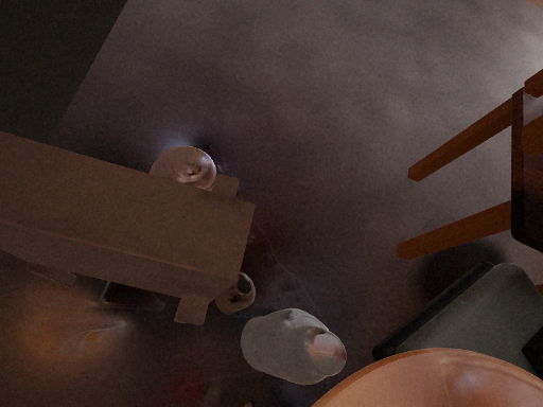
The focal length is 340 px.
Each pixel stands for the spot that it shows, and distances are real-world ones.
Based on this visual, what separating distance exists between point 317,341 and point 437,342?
39.8 cm

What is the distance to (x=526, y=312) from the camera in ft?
2.808

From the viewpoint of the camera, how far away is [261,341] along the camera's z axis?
648mm

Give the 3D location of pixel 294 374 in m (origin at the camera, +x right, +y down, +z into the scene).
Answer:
(0.038, 0.286, 0.560)

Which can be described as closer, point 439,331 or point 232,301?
point 232,301

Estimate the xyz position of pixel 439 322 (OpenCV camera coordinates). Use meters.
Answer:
(0.403, 0.286, 0.803)

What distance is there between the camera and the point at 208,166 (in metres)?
0.825

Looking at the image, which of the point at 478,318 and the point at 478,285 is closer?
the point at 478,318

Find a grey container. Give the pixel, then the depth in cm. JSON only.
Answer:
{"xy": [290, 353], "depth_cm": 55.7}

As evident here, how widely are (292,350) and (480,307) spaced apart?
0.552 metres

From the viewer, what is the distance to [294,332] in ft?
1.865

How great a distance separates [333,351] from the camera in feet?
1.728

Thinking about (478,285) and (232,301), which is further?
(478,285)

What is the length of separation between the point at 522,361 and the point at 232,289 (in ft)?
2.355

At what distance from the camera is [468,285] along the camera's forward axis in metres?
0.942

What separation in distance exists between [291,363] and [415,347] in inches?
14.23

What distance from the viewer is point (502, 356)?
31.17 inches

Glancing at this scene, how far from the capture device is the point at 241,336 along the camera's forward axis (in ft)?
2.745
